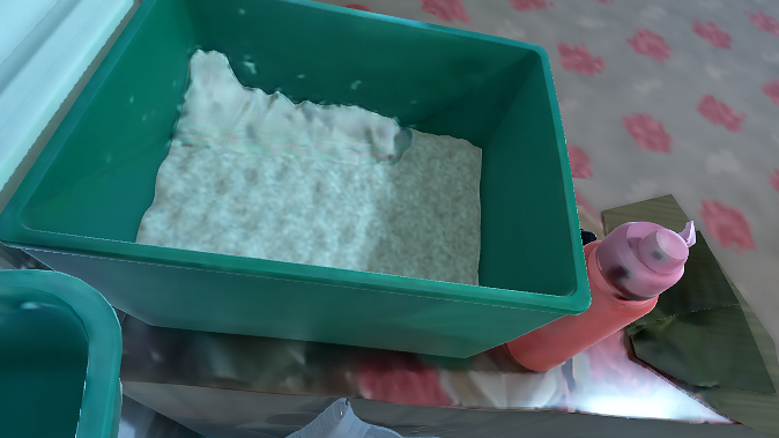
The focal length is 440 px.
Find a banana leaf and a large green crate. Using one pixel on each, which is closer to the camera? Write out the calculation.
Banana leaf: at (724, 336), depth ≈ 66.3 cm
Large green crate: at (517, 288), depth ≈ 47.1 cm
Depths: 47.1 < 66.3
Closer: large green crate
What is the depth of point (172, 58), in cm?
51.0
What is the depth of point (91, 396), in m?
0.22
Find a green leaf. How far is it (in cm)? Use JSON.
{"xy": [743, 410], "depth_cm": 61.5}
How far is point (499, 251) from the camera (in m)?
0.54
